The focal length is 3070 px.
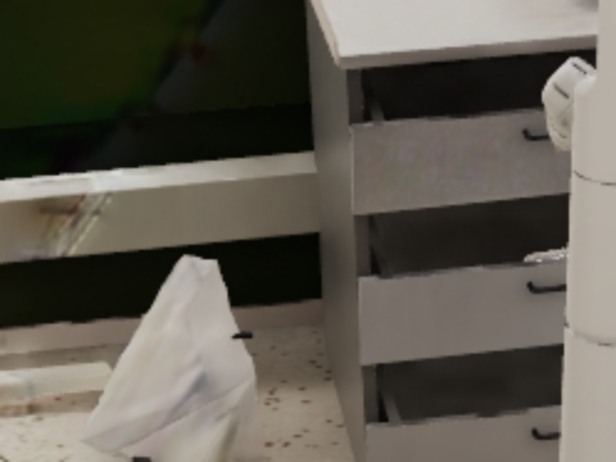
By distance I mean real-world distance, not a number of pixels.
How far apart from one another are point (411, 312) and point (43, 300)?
3.026 ft

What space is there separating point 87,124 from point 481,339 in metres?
0.90

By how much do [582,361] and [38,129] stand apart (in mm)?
1465

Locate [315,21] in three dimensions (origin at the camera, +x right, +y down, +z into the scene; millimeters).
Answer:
(12, -333, 4863)

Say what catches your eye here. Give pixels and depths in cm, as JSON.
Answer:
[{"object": "crumpled white sheet", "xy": [174, 361], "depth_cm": 487.9}]

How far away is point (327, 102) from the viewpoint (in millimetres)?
4773

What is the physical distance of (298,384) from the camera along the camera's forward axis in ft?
17.29

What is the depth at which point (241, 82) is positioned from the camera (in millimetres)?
5085

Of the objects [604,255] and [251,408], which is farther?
[251,408]

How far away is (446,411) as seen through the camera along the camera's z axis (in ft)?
16.19

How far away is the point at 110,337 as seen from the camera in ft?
17.24

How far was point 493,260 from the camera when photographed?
4.88 m

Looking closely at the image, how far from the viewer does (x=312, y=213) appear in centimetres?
512.2

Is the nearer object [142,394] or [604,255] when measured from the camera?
[604,255]

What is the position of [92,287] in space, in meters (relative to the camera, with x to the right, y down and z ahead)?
(-0.367, 0.097, 5.250)

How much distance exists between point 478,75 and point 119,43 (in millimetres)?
590

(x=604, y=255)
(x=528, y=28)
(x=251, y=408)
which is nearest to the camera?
(x=604, y=255)

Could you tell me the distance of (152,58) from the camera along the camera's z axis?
505.3 centimetres
